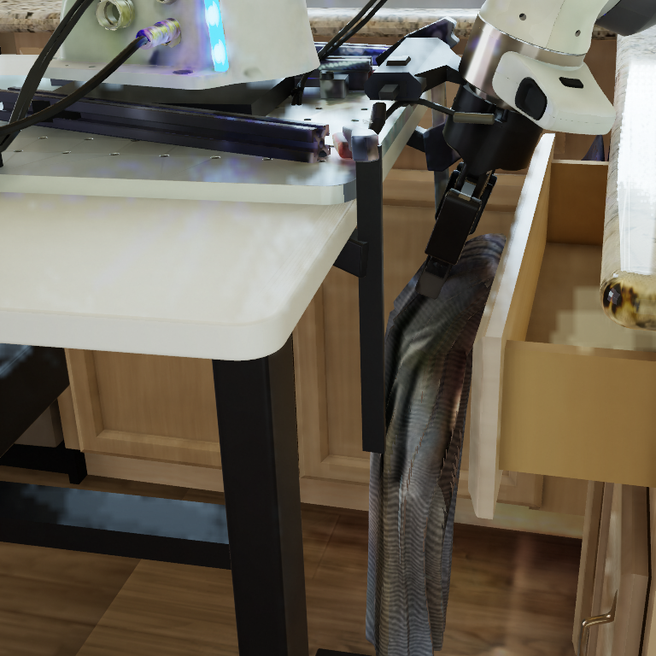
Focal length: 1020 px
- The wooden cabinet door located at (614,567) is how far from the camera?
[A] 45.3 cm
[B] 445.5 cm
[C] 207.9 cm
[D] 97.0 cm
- D
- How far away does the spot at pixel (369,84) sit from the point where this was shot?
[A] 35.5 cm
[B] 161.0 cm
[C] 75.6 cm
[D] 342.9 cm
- C
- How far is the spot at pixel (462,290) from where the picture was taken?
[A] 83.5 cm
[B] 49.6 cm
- A
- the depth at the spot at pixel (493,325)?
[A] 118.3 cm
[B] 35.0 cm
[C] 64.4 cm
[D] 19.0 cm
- C
